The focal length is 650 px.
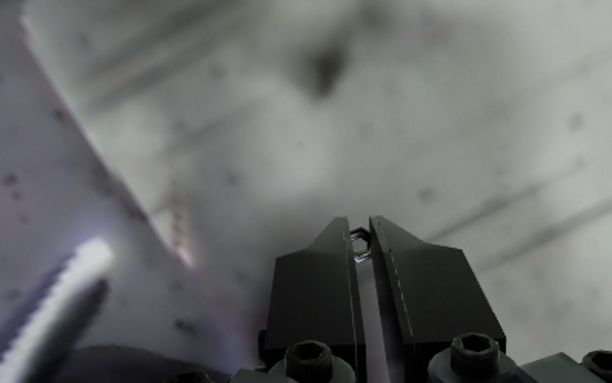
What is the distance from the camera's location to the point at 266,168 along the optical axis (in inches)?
7.75

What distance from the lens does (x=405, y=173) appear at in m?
0.197

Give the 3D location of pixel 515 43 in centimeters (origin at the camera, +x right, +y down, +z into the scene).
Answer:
(6.0, -4.2, 18.5)

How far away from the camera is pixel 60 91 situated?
19.1 centimetres

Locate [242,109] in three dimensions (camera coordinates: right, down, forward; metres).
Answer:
(-0.019, -0.024, 0.192)

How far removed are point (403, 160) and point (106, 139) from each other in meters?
0.089

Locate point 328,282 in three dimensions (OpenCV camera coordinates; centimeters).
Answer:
(0.3, 1.3, 9.4)

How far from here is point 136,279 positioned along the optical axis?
208 mm

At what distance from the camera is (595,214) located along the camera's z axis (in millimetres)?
199

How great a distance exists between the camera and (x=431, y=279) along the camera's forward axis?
94mm

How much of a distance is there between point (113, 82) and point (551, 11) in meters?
0.127

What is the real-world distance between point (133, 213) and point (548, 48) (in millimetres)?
133

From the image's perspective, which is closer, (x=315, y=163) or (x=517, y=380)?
(x=517, y=380)

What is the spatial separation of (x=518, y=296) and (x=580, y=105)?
6.3 centimetres

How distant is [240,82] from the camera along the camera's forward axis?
190 millimetres

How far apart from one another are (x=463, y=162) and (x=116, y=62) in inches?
4.18

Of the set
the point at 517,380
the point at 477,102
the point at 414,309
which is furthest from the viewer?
the point at 477,102

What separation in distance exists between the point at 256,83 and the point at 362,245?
59 mm

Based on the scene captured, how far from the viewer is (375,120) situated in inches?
7.57

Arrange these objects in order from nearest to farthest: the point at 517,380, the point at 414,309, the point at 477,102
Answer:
the point at 517,380
the point at 414,309
the point at 477,102

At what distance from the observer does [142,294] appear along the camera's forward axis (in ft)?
0.686

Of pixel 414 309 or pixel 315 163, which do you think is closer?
pixel 414 309

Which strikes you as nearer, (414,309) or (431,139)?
(414,309)
